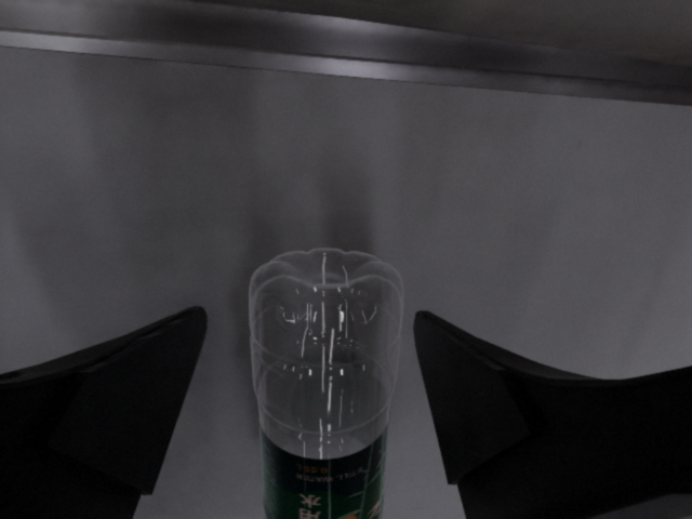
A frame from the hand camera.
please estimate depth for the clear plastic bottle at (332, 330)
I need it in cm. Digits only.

11.1

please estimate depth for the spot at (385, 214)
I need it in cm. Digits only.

17.0

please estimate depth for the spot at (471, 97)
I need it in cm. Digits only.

15.8

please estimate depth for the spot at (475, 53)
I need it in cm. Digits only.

19.2

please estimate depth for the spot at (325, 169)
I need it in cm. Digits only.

15.7

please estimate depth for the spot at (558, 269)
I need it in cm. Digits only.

20.3

